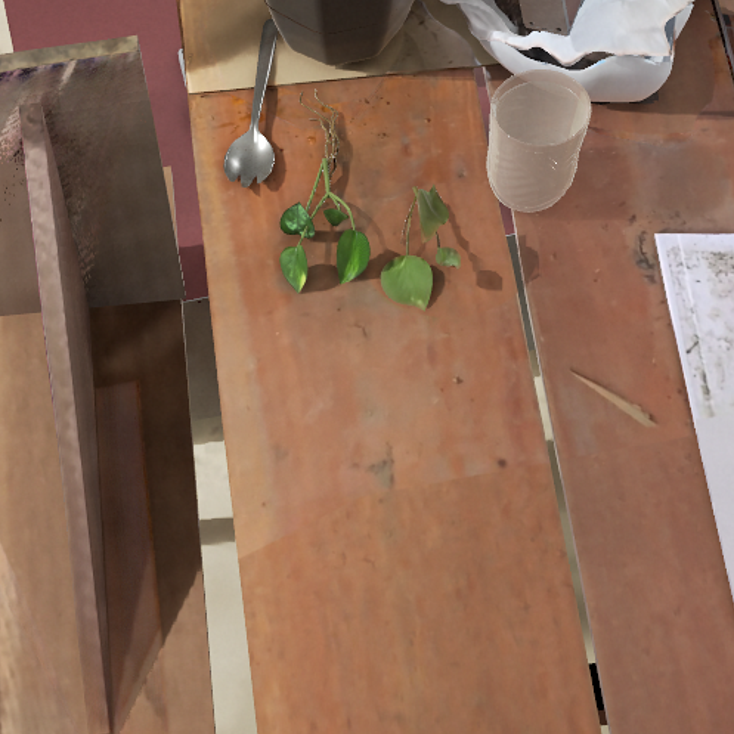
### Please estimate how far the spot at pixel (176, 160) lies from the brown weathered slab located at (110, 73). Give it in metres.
0.62

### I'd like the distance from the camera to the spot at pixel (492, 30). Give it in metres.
2.59

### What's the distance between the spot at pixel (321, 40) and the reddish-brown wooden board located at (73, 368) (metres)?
0.41

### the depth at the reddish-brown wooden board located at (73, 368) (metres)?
2.68

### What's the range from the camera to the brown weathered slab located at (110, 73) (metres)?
2.65

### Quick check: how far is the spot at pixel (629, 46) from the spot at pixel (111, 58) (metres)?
0.51

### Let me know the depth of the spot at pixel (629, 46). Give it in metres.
2.51

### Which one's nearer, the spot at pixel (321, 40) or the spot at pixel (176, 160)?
spot at pixel (321, 40)

